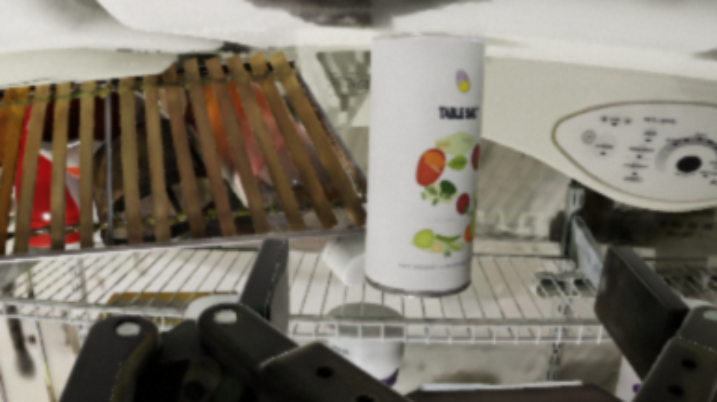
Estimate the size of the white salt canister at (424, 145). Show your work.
True size ≈ 9.1 cm
Endpoints: (420, 297), (428, 35)
Size in pixels = √((428 - 420)² + (297 - 35)²) = 262 px
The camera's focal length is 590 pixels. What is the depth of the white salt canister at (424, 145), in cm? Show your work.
Depth = focal length × true size / size in pixels = 590 × 9.1 / 262 = 20.5 cm
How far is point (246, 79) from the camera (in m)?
0.330
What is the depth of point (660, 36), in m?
0.127
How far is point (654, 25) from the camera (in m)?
0.122
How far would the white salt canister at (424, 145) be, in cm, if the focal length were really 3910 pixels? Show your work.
Depth = focal length × true size / size in pixels = 3910 × 9.1 / 262 = 135.8 cm
